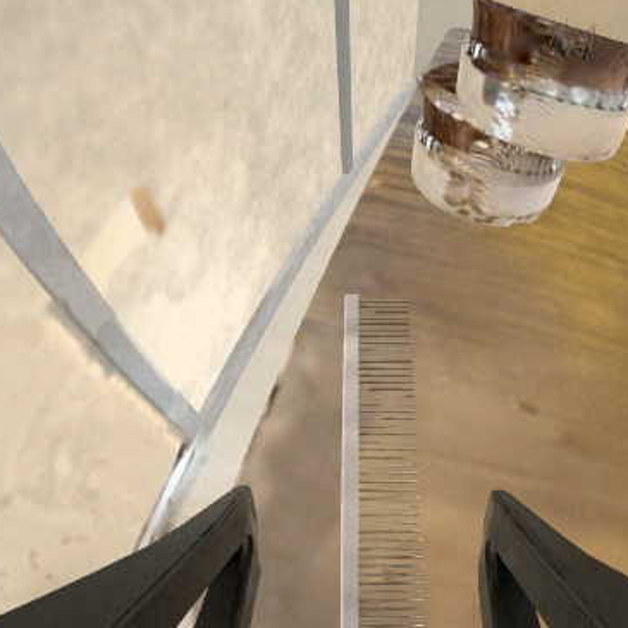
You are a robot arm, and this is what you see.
To face the surface at column 451, row 71 head-on, the hand should translate 4.3 cm right and 13.5 cm up.
The surface at column 551, row 73 lies to the gripper's right.
The planar move that aligns the end effector with the surface at column 484, row 30 is 4.7 cm right and 14.1 cm up.
The up/down offset of the surface at column 551, row 73 from the tool axis, in the end effector's frame, is 12.1 cm up.
